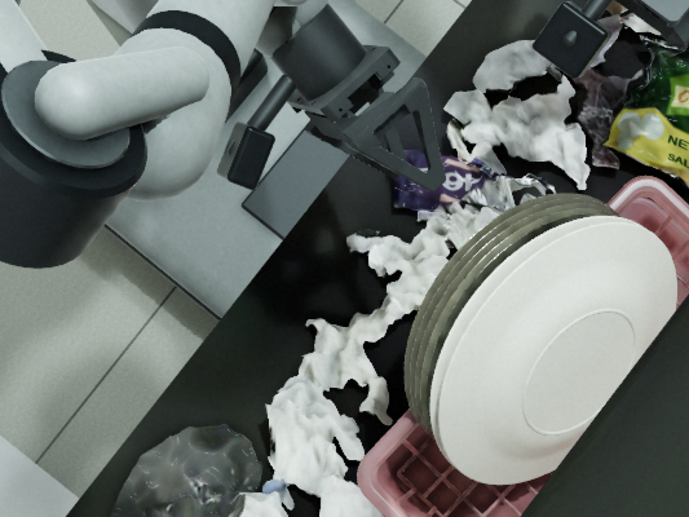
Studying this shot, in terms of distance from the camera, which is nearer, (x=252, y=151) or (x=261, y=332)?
(x=252, y=151)

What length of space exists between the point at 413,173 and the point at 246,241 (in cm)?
96.6

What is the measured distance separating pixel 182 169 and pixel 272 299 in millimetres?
577

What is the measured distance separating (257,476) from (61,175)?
0.663 meters

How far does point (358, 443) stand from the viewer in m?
1.218

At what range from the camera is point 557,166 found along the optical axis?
1263 mm

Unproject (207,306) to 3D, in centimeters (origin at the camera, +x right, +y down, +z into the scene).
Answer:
(-19.3, 6.8, 195.0)

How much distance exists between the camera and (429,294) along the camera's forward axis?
1057 mm

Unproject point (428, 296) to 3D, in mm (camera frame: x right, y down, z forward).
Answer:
(64, 29, 1057)

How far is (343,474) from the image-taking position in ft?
3.939

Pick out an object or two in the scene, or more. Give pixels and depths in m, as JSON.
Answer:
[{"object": "pink plastic dish rack", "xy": [380, 503], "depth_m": 1.112}, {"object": "plate", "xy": [462, 251], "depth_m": 1.054}, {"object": "large tissue", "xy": [292, 438], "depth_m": 1.204}]

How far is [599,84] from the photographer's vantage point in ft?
4.125

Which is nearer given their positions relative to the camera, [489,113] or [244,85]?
[489,113]

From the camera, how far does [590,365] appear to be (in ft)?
3.634

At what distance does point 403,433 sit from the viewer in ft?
3.673

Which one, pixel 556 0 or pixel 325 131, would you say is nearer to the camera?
pixel 325 131

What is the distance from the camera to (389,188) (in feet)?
4.159

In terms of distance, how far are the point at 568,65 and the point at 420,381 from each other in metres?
0.268
